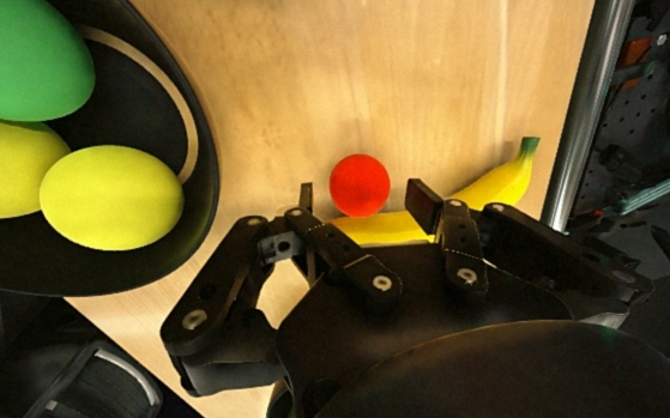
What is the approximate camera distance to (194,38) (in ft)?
0.461

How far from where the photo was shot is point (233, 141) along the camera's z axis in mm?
169

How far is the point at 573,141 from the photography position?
22.6 cm

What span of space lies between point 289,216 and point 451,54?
6.08 inches

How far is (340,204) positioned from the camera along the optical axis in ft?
0.521

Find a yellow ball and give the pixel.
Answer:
(85, 209)

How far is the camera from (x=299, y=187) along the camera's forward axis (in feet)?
0.624

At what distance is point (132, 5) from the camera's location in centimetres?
8.6

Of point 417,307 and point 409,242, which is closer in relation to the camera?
point 417,307

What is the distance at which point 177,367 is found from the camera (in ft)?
0.212

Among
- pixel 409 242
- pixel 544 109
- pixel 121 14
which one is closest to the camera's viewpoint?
pixel 409 242

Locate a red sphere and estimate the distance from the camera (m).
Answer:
(362, 183), 0.145 m

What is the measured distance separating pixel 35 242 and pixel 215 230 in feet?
0.321

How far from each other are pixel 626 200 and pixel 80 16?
69.0 cm

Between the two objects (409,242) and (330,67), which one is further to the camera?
(330,67)

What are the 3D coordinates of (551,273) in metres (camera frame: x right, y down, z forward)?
(0.082, 0.024, 0.087)

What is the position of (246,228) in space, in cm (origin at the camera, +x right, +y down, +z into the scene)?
(-3.5, 0.8, 9.6)

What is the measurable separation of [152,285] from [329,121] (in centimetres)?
21.4

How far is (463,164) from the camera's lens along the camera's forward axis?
0.196 m
